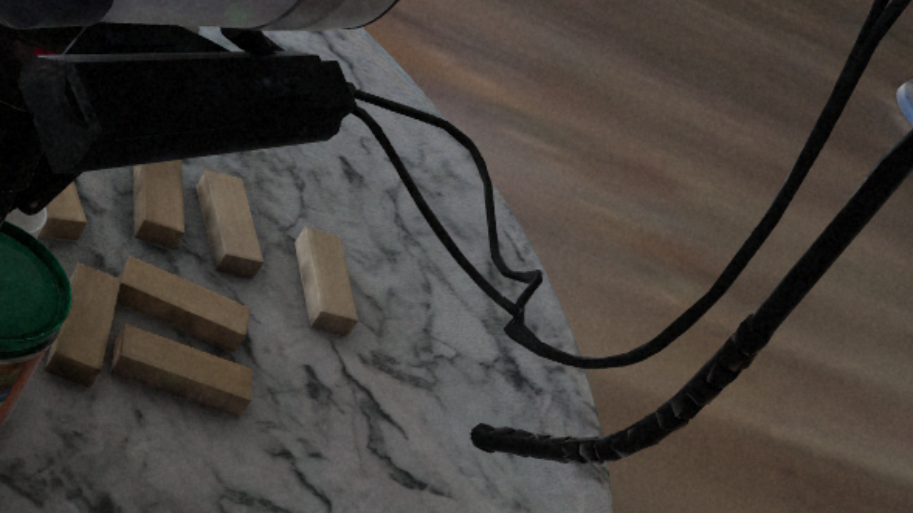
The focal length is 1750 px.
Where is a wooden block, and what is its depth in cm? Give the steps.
Position in the image: (158, 361)
Edge pixels: (114, 347), (250, 395)
Span in the image = √((250 - 114)² + (395 - 347)²) = 144 px
Actual span ≈ 7.7 cm
Distance from the camera = focal length · actual span / span in the image = 1750 · 7.7 / 144 = 93.6 cm
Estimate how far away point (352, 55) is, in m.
1.305
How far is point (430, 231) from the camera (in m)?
1.187
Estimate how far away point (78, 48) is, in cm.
65.3
